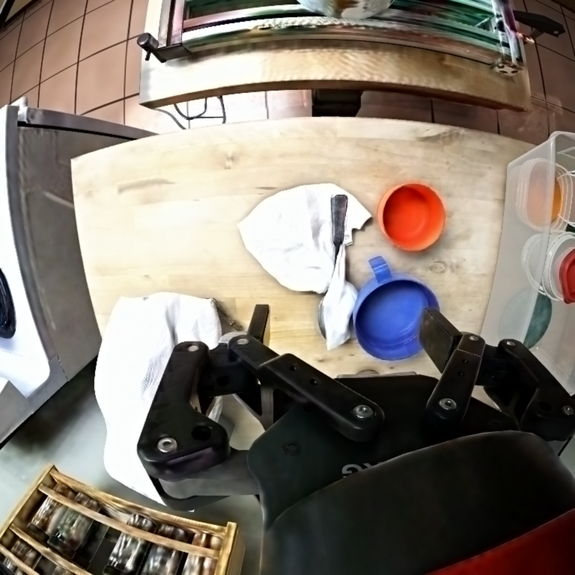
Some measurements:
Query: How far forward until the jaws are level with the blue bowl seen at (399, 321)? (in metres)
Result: I'd say 0.185 m.
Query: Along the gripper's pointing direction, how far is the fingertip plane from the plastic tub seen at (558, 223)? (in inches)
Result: Around 5.3 in to go.
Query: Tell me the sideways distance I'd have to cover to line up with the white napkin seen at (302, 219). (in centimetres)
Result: About 2.1 cm to the left.
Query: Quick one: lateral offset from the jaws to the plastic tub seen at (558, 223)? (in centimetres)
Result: That's 32.4 cm to the right.
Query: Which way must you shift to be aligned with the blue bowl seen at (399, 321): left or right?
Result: I'd say right.
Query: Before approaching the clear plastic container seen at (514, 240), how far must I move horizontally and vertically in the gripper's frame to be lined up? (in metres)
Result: It's 0.244 m to the right and 0.028 m up in the gripper's frame.
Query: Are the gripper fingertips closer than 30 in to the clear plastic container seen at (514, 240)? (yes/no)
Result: Yes
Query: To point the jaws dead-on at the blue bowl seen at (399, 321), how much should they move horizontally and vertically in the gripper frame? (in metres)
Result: The sideways and vertical offset from the gripper's axis to the blue bowl seen at (399, 321) is 0.113 m to the right and 0.100 m down.
